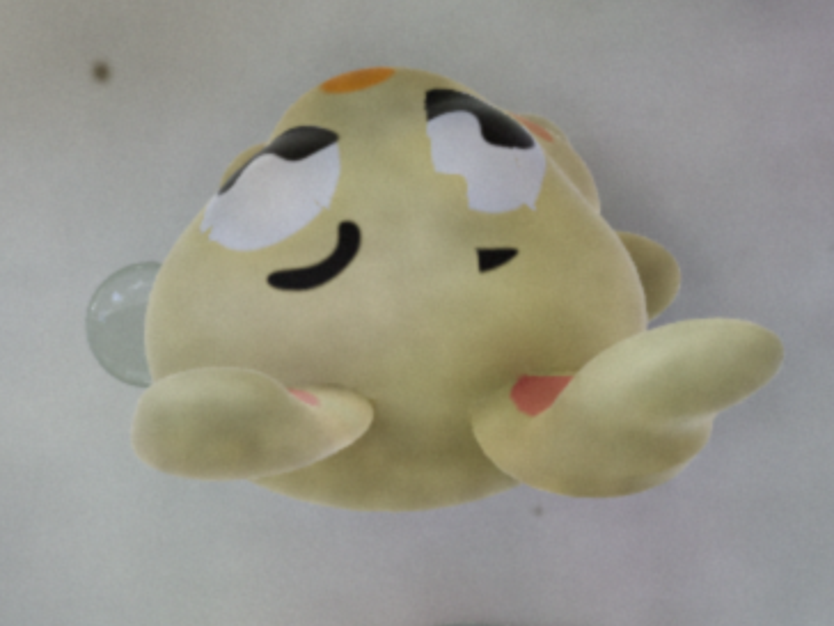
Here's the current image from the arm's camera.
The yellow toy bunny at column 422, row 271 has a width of 4.6 centimeters.
